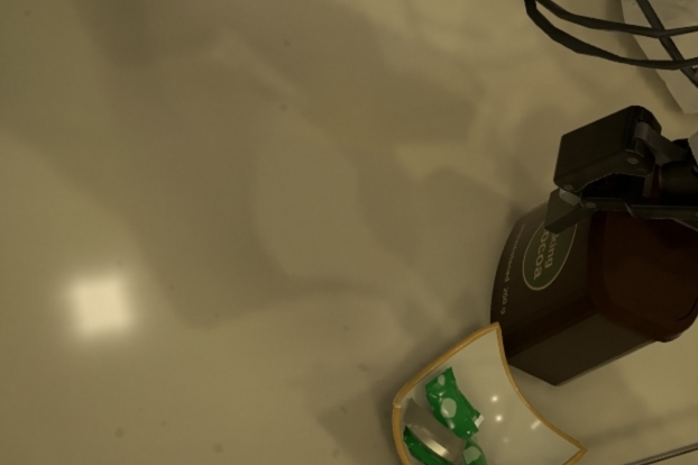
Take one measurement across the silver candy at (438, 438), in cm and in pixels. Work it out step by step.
True size ≈ 3.8 cm
Edge pixels: (405, 412), (461, 457)
Size in pixels = √((461 - 405)² + (457 - 412)²) = 72 px
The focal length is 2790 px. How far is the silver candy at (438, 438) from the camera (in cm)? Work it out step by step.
Distance from the camera = focal length · true size / size in pixels = 2790 · 3.8 / 72 = 147.2 cm
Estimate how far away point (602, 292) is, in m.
1.388
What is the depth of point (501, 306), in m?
1.471
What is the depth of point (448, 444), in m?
1.407
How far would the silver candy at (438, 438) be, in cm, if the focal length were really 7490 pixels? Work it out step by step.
Distance from the camera = focal length · true size / size in pixels = 7490 · 3.8 / 72 = 395.3 cm
